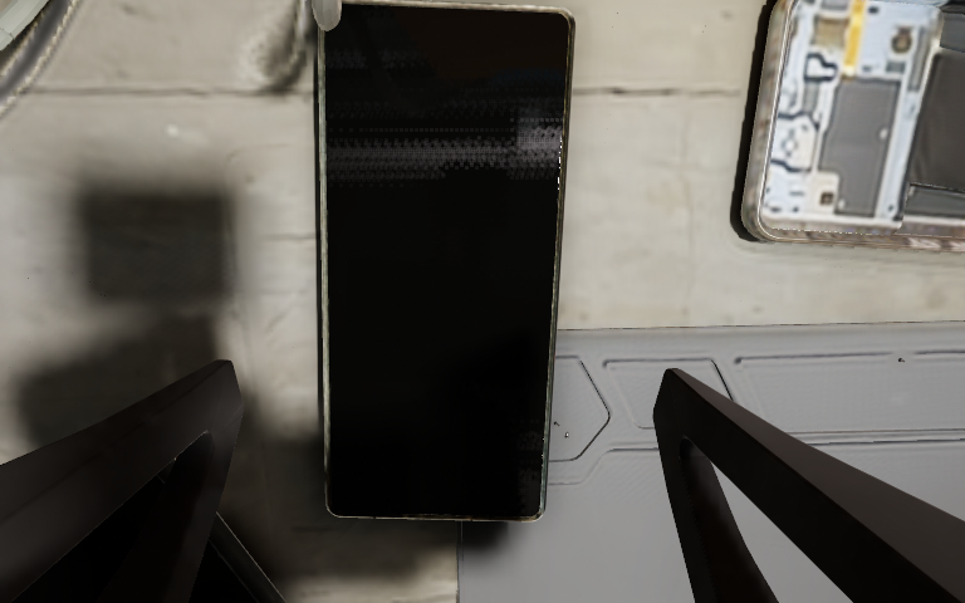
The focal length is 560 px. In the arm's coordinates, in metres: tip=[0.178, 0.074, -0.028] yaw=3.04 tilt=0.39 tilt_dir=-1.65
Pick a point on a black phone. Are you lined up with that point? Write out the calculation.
Black phone: at (416, 135)
Where the gripper would land: (455, 318)
Error right in the picture ≈ -0.014 m
Error up in the picture ≈ 0.057 m
Picture right, in the arm's axes = (cos(yaw), sin(yaw)) = (cos(3.04), sin(3.04)) = (-0.995, 0.101)
Picture up, in the arm's axes = (-sin(yaw), cos(yaw)) = (-0.101, -0.995)
Move = error right · picture right + error up · picture up = -0.014 · (-0.995, 0.101) + 0.057 · (-0.101, -0.995) = (0.008, -0.058) m
Target = tip + move = (0.178, 0.074) + (0.008, -0.058) = (0.186, 0.016) m
Distance to move = √(0.008² + (-0.058)²) = 0.059 m
Lined up (within 0.02 m)? 0.059 ≥ 0.02, so no
